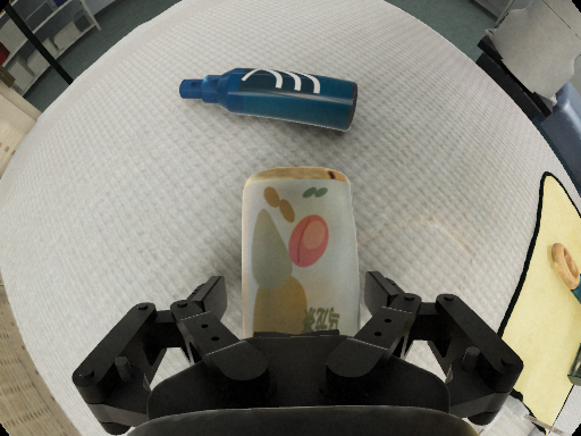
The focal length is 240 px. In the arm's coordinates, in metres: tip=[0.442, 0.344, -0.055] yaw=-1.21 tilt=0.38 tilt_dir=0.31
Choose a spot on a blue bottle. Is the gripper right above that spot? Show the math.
Blue bottle: at (226, 92)
Going straight down, the gripper lands at: (294, 285)
Error right in the picture ≈ -0.048 m
Error up in the picture ≈ 0.140 m
Picture right, in the arm's axes = (cos(yaw), sin(yaw)) = (cos(-1.21), sin(-1.21)) = (0.353, -0.936)
Picture up, in the arm's axes = (-sin(yaw), cos(yaw)) = (0.936, 0.353)
Move = error right × picture right + error up × picture up = -0.048 × (0.353, -0.936) + 0.140 × (0.936, 0.353) = (0.114, 0.094) m
Target = tip + move = (0.442, 0.344) + (0.114, 0.094) = (0.556, 0.438) m
Distance to move = √(0.114² + 0.094²) = 0.148 m
Lined up (within 0.02 m)? 0.148 ≥ 0.02, so no
